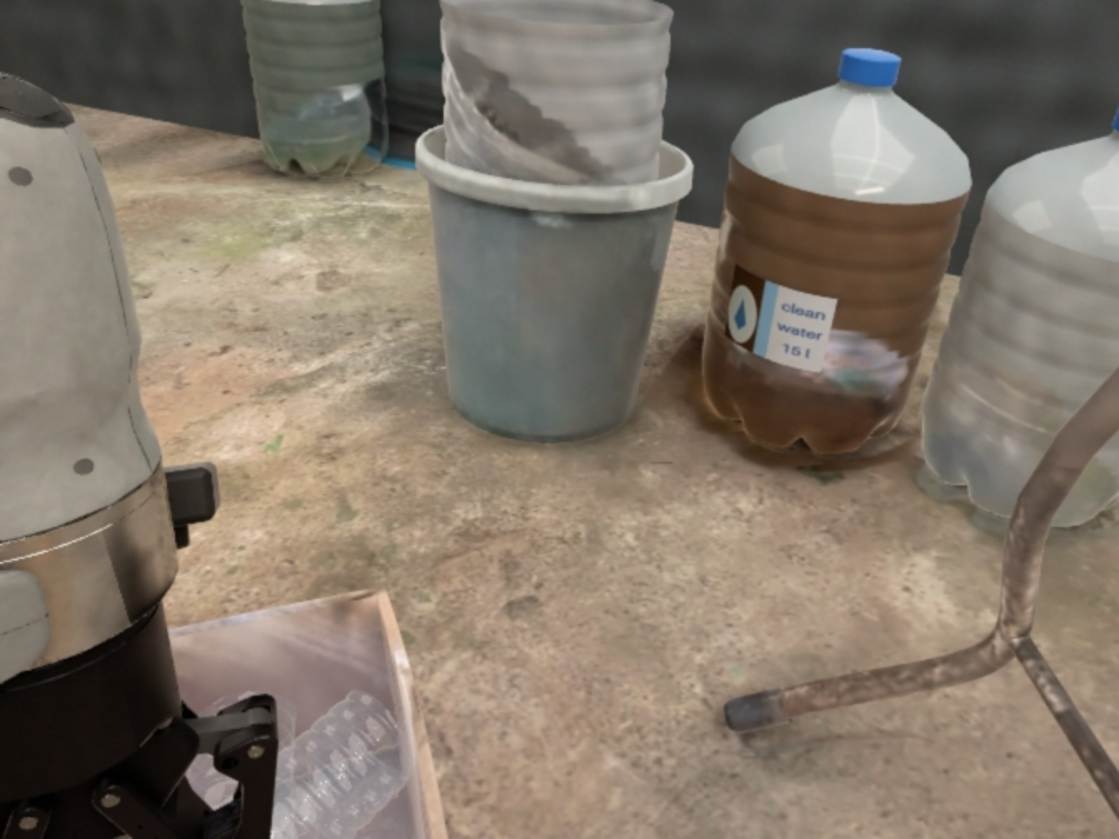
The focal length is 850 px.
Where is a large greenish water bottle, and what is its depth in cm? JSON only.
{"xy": [316, 92], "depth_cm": 154.9}
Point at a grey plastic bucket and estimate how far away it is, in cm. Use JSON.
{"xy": [514, 286], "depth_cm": 87.0}
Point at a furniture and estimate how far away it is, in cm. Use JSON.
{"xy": [1109, 419], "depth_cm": 47.1}
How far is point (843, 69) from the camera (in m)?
0.879
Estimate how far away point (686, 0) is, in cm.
143.8
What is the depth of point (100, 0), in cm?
180.0
